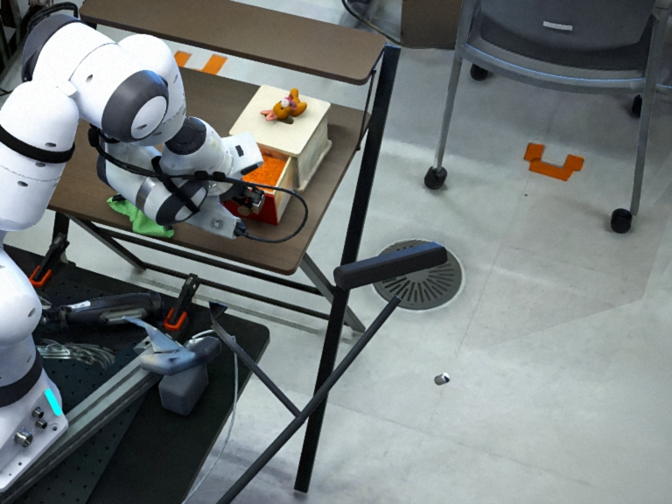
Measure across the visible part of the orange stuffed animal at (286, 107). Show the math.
Physical span ≈ 7.1 cm
Edge pixels: (270, 120), (299, 99)
Span in the image = sqrt((299 - 270)^2 + (120 - 99)^2) = 36 px
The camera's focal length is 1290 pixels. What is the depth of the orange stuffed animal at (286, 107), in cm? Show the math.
Distance = focal length * physical span / span in the image = 1290 * 7.1 / 36 = 254.4 cm
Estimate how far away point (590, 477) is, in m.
2.889
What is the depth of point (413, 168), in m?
3.518
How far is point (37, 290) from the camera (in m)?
2.279
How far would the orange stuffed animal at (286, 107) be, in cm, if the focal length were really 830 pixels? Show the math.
Distance = focal length * physical span / span in the image = 830 * 7.1 / 36 = 163.7 cm
